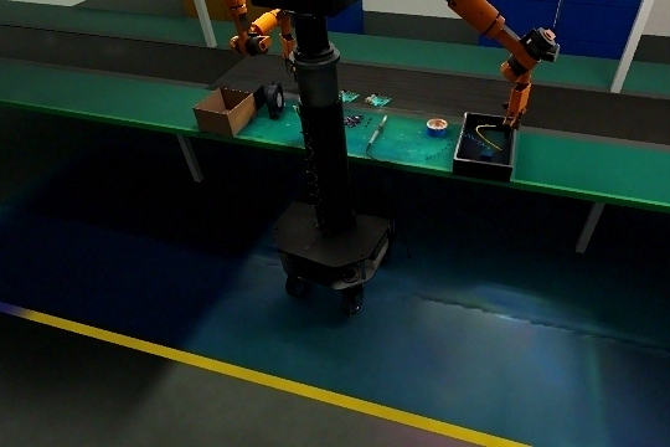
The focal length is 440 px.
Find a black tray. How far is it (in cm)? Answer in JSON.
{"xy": [486, 129], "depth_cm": 196.8}
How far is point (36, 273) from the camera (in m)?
2.27
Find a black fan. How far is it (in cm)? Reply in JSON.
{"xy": [276, 104], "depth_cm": 204.6}
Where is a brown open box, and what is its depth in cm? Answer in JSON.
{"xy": [226, 127], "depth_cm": 192.8}
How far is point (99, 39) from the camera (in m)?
2.82
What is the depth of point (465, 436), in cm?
165.9
